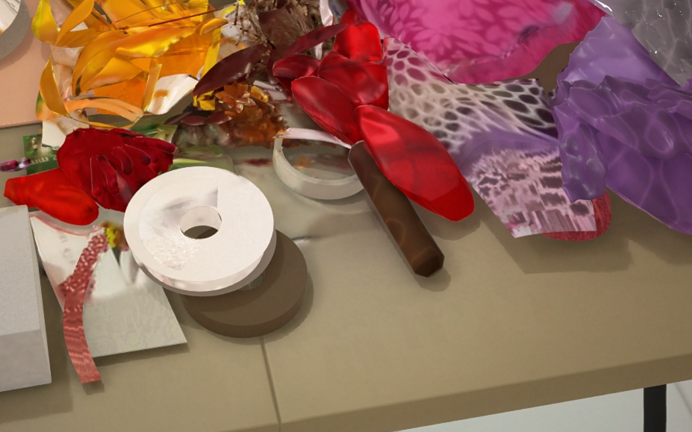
[INFO] the ribbon spool at (237, 261) depth: 85.1 cm
[INFO] the tape roll at (299, 186) depth: 95.0 cm
[INFO] the red satin bow at (345, 112) depth: 95.2 cm
[INFO] the red artificial flower at (95, 166) depth: 89.5 cm
[INFO] the spot at (678, 195) depth: 92.2 cm
[INFO] the spot at (549, 124) depth: 97.5 cm
[INFO] the spot at (66, 328) depth value: 83.9 cm
